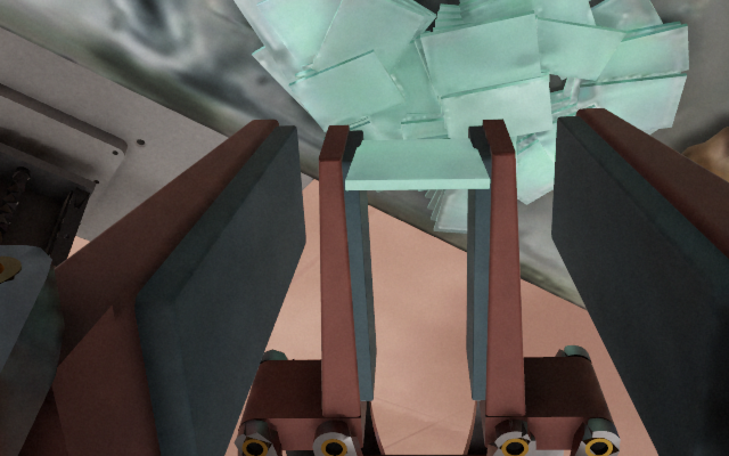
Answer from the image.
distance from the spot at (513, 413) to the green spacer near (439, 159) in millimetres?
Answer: 65
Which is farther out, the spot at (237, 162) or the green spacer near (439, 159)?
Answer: green spacer near (439, 159)
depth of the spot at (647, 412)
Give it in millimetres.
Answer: 65
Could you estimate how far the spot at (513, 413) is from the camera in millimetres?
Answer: 159
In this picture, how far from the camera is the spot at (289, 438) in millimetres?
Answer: 166
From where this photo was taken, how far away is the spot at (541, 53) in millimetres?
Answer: 220
